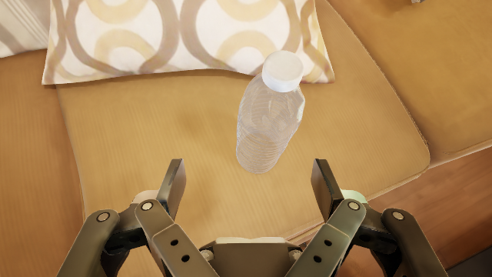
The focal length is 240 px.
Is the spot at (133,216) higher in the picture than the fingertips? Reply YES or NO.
NO.

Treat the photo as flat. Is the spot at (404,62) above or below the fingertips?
Above.

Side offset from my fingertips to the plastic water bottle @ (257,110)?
Right by 0.3 inches.

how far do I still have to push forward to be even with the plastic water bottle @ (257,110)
1.5 inches.

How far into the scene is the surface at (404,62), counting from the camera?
17.6 inches.

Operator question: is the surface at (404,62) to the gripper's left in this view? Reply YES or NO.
NO.

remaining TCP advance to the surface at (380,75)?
11.3 inches.

